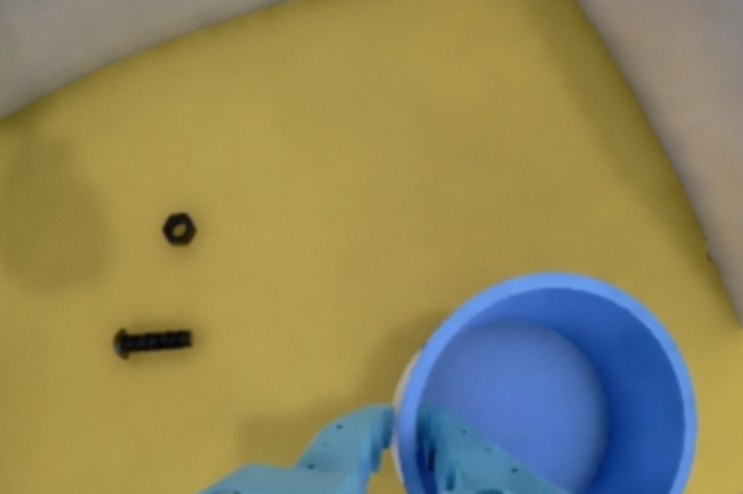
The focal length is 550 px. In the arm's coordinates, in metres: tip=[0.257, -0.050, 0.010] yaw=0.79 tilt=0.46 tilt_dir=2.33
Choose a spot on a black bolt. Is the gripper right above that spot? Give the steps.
Black bolt: at (137, 345)
Spot straight below the gripper: (357, 408)
Error right in the image ≈ -0.090 m
Error up in the image ≈ 0.023 m
Image right, in the arm's axes = (cos(yaw), sin(yaw)) = (cos(0.79), sin(0.79)) = (0.704, 0.710)
Image up, in the arm's axes = (-sin(yaw), cos(yaw)) = (-0.710, 0.704)
Move = error right × image right + error up × image up = -0.090 × (0.704, 0.710) + 0.023 × (-0.710, 0.704) = (-0.080, -0.048) m
Target = tip + move = (0.257, -0.050) + (-0.080, -0.048) = (0.177, -0.098) m
Length of the move = √((-0.080)² + (-0.048)²) = 0.093 m
Lined up (within 0.02 m)? 0.093 ≥ 0.02, so no
